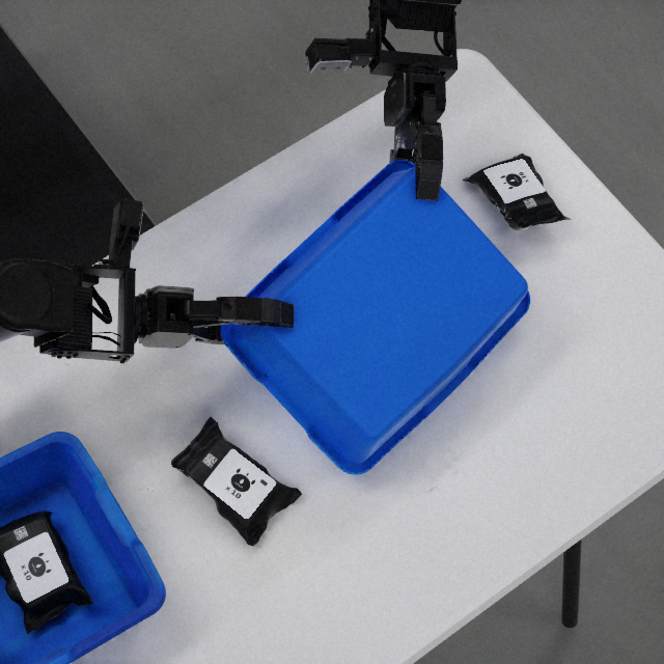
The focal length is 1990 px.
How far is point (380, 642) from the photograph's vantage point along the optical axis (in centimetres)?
219.4

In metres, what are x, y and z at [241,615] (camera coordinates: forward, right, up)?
(2.200, -0.100, -0.314)

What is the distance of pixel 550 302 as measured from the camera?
7.834ft

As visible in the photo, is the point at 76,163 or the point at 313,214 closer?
the point at 313,214

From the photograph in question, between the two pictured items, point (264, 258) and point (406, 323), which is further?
point (264, 258)

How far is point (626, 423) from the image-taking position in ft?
7.621

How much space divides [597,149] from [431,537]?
4.213 feet

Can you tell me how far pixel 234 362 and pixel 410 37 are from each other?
126.5 cm

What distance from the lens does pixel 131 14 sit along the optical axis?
11.305 feet

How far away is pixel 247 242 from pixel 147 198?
0.913 meters

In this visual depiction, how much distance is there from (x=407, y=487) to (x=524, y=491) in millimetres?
135

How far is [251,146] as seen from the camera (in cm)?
334.0

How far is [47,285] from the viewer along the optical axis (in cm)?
206.2

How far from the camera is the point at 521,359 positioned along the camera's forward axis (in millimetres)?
2353

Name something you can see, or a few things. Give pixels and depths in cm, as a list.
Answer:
- blue bin [358,294]: 221.1 cm
- black packet [525,189]: 240.6 cm

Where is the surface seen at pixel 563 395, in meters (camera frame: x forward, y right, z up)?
(2.335, 0.272, -0.075)

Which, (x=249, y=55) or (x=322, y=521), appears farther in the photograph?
(x=249, y=55)

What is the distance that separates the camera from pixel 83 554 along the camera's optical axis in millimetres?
2221
